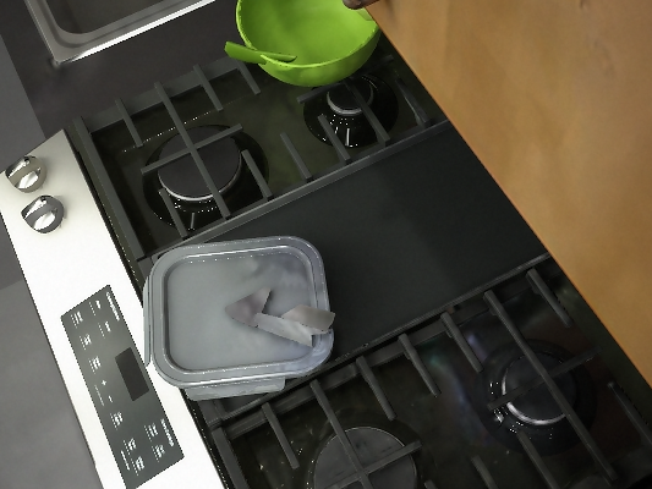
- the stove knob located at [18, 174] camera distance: 1163 millimetres
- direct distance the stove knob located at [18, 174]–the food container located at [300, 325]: 475 millimetres
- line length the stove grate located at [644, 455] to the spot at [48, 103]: 972 millimetres
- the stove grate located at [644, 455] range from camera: 935 millimetres
